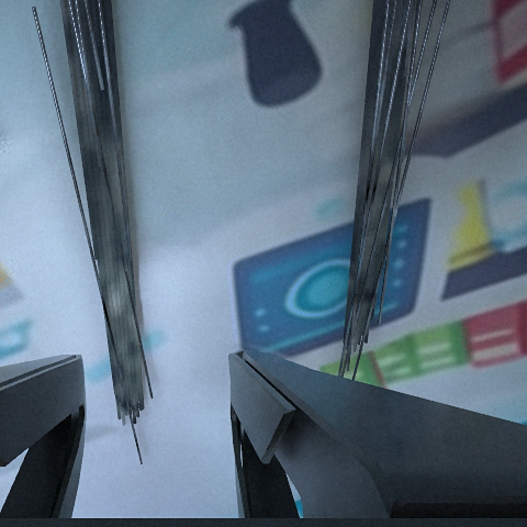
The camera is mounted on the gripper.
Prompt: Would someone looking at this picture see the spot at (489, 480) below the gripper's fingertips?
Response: Yes.

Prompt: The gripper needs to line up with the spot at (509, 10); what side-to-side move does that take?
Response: Right 0.078 m.

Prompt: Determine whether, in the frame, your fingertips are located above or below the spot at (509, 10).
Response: Below.

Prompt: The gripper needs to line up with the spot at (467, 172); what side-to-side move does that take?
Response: Right 0.079 m.

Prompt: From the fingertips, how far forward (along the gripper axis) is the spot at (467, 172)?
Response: Approx. 0.050 m.

